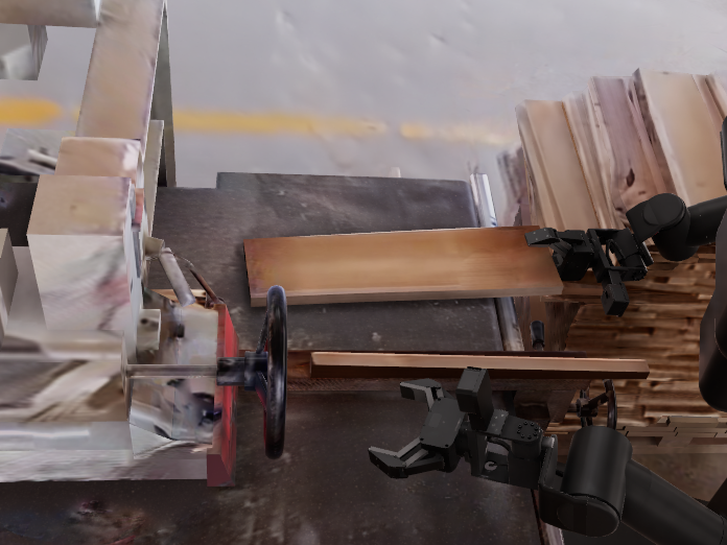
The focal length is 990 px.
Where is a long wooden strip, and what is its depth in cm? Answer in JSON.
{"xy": [350, 360], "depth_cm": 148.2}
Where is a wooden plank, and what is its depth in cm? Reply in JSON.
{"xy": [451, 256], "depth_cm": 171.7}
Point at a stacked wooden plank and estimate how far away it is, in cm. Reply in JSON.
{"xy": [604, 156], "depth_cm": 210.8}
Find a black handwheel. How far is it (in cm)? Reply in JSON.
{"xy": [268, 381], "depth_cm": 119.3}
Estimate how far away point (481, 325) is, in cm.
164.7
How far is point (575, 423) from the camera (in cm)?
232.2
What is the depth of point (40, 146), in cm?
201.4
